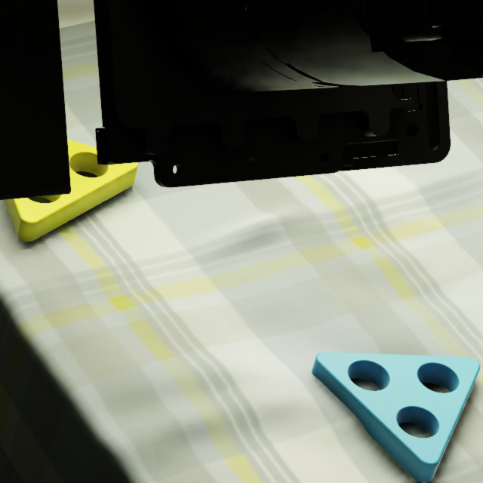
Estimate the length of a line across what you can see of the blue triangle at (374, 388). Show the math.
True size ≈ 4.6 cm
Endpoints: (314, 362), (456, 424)
Apparent size = √((456 - 314)² + (424 - 362)²) = 155 px
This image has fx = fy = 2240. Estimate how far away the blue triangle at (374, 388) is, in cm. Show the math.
Distance = focal length × true size / apparent size = 2240 × 4.6 / 155 = 66.5 cm
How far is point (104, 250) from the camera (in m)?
0.709
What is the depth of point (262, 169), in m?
0.555
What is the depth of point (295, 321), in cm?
69.8
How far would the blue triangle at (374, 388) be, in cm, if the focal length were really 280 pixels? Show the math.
Distance = focal length × true size / apparent size = 280 × 4.6 / 155 = 8.3 cm
